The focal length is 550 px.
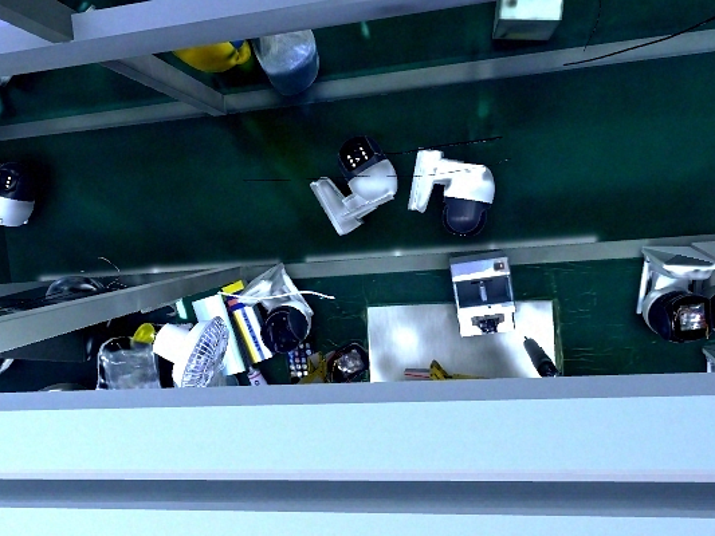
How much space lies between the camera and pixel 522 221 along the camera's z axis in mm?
1349

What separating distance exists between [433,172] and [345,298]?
1.303ft

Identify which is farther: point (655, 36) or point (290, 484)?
point (655, 36)

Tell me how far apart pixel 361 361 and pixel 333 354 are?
0.069m

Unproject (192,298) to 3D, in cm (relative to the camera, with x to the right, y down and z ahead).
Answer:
(-45.4, 8.3, 149.2)

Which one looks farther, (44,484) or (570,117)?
(570,117)

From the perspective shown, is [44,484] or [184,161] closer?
[44,484]

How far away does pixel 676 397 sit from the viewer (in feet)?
0.964

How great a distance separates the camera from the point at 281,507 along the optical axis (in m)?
0.339

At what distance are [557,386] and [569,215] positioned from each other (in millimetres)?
1099

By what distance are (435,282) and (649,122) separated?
2.012 ft

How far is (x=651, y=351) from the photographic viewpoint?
133.7cm

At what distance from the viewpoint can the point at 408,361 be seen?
1.420 m

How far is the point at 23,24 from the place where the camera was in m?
0.747

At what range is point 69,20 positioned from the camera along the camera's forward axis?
811 mm

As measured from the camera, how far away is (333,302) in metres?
1.437

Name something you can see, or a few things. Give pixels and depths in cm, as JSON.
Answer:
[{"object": "screw feeder", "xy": [480, 306], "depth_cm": 123.0}]

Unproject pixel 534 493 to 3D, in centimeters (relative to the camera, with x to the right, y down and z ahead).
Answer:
(10.6, 13.6, 33.4)
